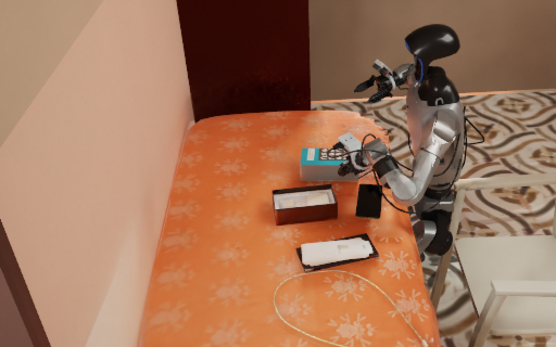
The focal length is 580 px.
Depth comparison between point column 4, row 18 and the white phone packaging at column 314, row 254: which is farther?
A. point column 4, row 18 B. the white phone packaging at column 314, row 254
B.

Please verify whether the lens is less than 4 m from the open phone box at column 279, row 214.
A. No B. Yes
B.

Please report the distance between the lens and the smartphone at column 373, row 202.
A. 3.6 m B. 1.8 m
B.

Point column 279, row 209 and point column 71, row 2: which one is nearer to the camera?
A. point column 71, row 2 B. point column 279, row 209
A.

